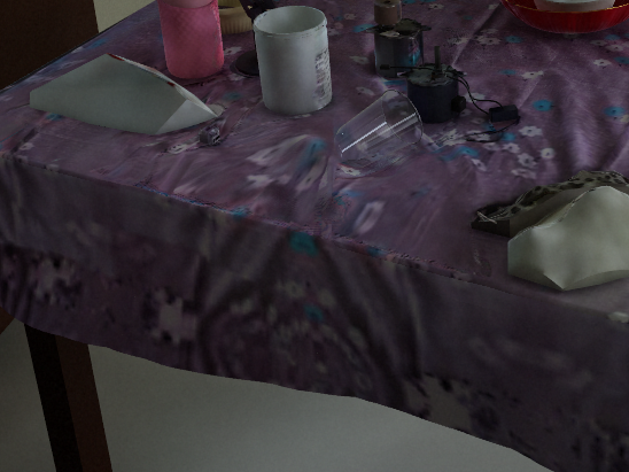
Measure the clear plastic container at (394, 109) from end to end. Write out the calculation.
Real size ≈ 9.8 cm
Edge pixels: (345, 161), (414, 106)
Size in pixels = √((414 − 345)² + (161 − 106)²) = 88 px
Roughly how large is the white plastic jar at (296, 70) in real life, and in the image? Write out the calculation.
Real size ≈ 13.4 cm
Edge pixels: (287, 5), (302, 113)
Size in pixels = √((302 − 287)² + (113 − 5)²) = 109 px
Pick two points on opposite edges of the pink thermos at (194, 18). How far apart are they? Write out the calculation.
Real size ≈ 7.4 cm
Edge pixels: (160, 23), (219, 16)
Size in pixels = √((219 − 160)² + (23 − 16)²) = 59 px
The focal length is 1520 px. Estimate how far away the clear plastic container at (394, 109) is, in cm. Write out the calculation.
Depth = focal length × real size ÷ size in pixels = 1520 × 9.8 ÷ 88 = 169.3 cm
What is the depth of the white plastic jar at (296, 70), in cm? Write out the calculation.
Depth = focal length × real size ÷ size in pixels = 1520 × 13.4 ÷ 109 = 186.9 cm
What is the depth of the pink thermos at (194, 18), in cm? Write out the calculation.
Depth = focal length × real size ÷ size in pixels = 1520 × 7.4 ÷ 59 = 190.6 cm
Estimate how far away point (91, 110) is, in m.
1.855
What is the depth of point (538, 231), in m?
1.462
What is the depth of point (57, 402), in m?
2.078
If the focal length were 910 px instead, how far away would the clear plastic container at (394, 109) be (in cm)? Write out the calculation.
Depth = focal length × real size ÷ size in pixels = 910 × 9.8 ÷ 88 = 101.3 cm
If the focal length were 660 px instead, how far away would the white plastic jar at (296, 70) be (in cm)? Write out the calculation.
Depth = focal length × real size ÷ size in pixels = 660 × 13.4 ÷ 109 = 81.1 cm
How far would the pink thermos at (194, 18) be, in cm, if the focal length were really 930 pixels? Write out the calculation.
Depth = focal length × real size ÷ size in pixels = 930 × 7.4 ÷ 59 = 116.6 cm
